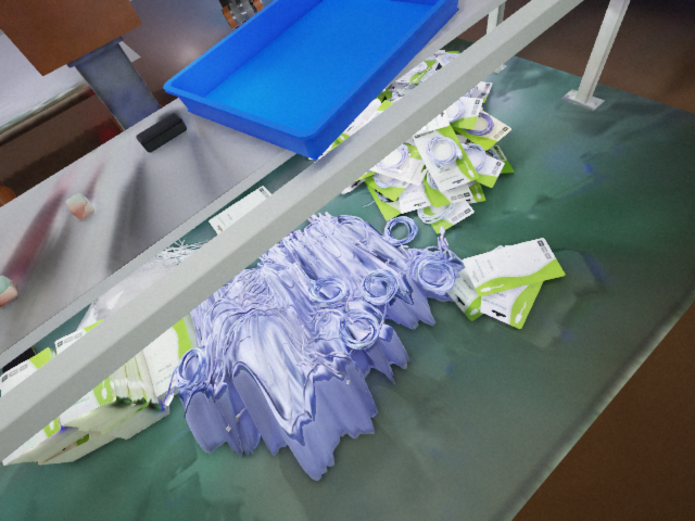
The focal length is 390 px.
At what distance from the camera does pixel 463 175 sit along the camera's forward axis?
918 mm

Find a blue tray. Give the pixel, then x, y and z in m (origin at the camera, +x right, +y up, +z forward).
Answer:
(266,91), at (-0.128, 0.267, 0.609)

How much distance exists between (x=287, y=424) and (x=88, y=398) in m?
0.36

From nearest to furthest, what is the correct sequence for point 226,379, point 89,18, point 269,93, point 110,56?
point 269,93 → point 226,379 → point 89,18 → point 110,56

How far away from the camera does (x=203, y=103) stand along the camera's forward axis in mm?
538

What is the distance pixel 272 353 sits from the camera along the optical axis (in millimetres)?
720

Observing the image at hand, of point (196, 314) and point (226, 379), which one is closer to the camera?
point (226, 379)

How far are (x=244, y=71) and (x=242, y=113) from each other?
20.3 cm

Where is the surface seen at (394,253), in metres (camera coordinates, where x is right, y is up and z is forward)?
(0.111, 0.017, 0.907)

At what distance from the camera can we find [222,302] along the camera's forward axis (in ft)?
2.73

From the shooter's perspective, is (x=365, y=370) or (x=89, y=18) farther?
(x=89, y=18)

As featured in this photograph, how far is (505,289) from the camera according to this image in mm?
794

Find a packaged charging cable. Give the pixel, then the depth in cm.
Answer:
[440,152], 94.6 cm

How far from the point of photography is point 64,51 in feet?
2.99

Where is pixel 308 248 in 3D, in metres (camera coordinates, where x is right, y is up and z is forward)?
(-0.089, 0.029, 0.885)

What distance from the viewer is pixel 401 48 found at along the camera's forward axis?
0.53 metres

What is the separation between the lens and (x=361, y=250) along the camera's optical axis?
2.859 feet

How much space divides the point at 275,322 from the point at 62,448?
458 mm

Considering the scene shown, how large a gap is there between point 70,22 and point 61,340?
72.1cm
